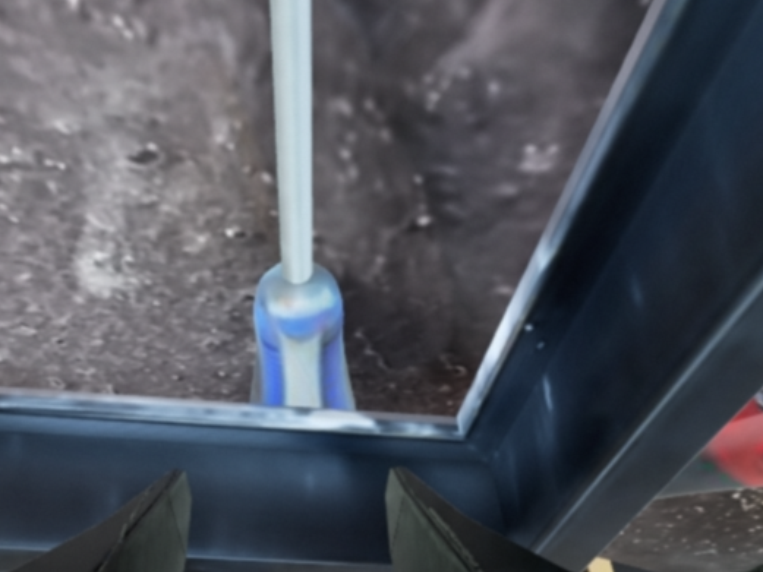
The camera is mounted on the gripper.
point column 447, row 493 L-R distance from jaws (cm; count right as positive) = 4
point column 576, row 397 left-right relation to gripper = right
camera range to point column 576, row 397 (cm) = 14
